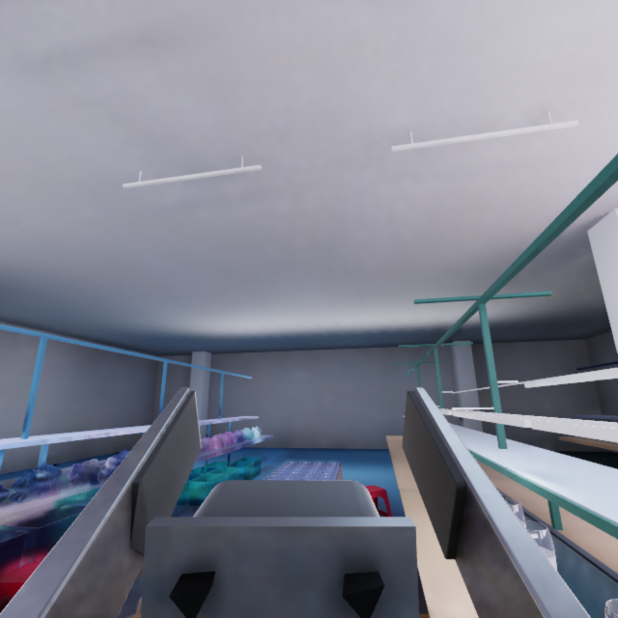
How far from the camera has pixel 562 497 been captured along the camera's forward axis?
3.386 feet

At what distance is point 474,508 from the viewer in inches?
3.63

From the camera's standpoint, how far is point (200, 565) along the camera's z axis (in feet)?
0.112

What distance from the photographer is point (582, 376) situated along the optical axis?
1.474 metres

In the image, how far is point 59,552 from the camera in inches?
3.01

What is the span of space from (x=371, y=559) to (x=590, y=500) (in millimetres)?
1341

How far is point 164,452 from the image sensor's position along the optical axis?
11.4 centimetres

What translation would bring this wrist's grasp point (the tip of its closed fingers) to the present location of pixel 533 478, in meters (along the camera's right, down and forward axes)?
(0.829, 0.576, 1.129)

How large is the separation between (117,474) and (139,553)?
25 millimetres

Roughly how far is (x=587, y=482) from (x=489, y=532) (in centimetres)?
155.4

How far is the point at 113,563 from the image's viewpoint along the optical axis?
0.088 meters

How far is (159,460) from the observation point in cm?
11.0

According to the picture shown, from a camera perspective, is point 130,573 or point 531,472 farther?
point 531,472

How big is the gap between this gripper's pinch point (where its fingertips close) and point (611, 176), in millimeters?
1324

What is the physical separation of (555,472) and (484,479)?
169.4 centimetres

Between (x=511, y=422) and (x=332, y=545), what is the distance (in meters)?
1.413

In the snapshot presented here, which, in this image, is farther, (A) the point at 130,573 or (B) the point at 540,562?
(A) the point at 130,573

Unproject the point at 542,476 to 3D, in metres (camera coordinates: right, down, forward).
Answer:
(0.879, 0.632, 1.310)

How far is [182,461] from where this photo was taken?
12.9 cm

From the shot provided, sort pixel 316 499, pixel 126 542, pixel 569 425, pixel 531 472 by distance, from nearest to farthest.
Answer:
pixel 316 499, pixel 126 542, pixel 569 425, pixel 531 472

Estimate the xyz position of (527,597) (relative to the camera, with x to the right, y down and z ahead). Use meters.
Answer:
(0.044, 0.058, 0.070)

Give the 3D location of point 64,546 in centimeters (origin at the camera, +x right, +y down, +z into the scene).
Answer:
(-5.5, 5.3, 7.8)

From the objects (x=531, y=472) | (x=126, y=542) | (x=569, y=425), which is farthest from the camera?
(x=531, y=472)

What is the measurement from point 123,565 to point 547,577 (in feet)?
0.334

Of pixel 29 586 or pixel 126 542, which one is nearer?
pixel 29 586

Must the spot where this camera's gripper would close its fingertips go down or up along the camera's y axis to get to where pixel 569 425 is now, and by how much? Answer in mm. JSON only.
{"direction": "down", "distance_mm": 234}

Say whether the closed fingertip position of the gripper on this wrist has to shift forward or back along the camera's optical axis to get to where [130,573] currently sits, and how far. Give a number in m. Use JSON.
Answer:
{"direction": "back", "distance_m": 0.053}
